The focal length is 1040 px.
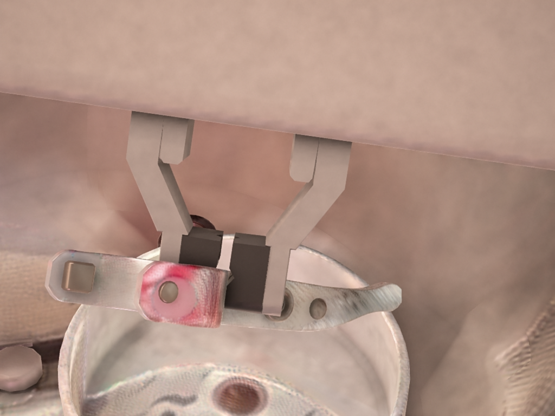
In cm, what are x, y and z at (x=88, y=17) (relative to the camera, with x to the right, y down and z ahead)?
(-4.4, -4.4, 24.0)

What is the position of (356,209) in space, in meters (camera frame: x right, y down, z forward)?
(0.032, 0.001, 0.429)

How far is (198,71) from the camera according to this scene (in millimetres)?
242

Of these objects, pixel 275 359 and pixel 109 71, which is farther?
pixel 275 359

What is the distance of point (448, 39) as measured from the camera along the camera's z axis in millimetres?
241

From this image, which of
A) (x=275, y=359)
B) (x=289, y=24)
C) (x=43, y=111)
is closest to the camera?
(x=289, y=24)

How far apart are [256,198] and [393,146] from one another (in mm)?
207

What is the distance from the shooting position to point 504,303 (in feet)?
1.28

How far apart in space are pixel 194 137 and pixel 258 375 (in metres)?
0.11

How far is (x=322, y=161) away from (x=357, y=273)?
0.18 m

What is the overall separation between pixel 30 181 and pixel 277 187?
10.7 centimetres

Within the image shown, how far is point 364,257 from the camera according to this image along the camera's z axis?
0.42 meters

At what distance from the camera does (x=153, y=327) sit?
0.41m

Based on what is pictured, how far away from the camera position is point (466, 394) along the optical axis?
38.0cm

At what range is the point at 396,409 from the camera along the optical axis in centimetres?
34.4

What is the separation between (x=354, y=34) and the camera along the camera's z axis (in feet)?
0.79

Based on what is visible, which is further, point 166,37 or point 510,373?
point 510,373

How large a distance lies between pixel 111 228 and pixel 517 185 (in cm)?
17.4

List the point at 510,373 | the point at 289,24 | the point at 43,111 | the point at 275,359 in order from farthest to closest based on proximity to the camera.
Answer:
1. the point at 43,111
2. the point at 275,359
3. the point at 510,373
4. the point at 289,24

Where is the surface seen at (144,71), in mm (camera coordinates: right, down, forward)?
(-31, -32, 242)

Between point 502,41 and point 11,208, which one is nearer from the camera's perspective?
point 502,41

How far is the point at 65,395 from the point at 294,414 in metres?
0.09

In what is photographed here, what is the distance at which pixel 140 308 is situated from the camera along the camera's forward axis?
0.24 m
